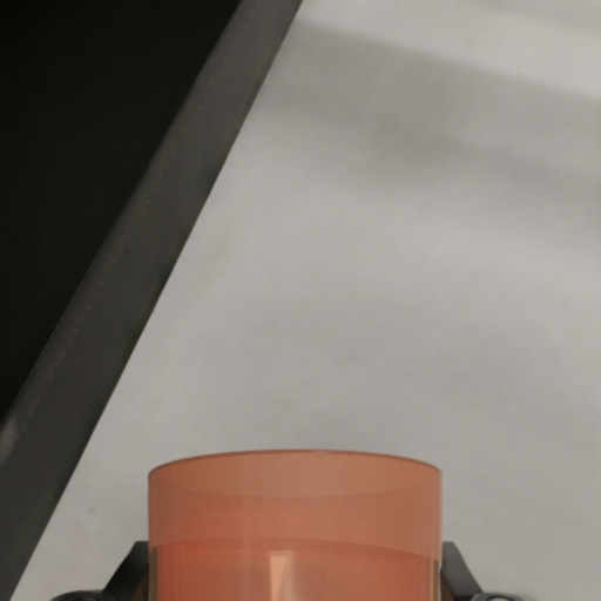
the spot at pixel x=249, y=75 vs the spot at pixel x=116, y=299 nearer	the spot at pixel x=116, y=299
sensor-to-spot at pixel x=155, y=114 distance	25.9cm
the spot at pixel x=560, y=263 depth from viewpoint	31.1cm
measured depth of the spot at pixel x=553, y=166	33.5cm
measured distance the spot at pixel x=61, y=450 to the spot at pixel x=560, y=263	22.6cm
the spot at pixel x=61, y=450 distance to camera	26.4cm
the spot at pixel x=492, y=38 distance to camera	37.6cm
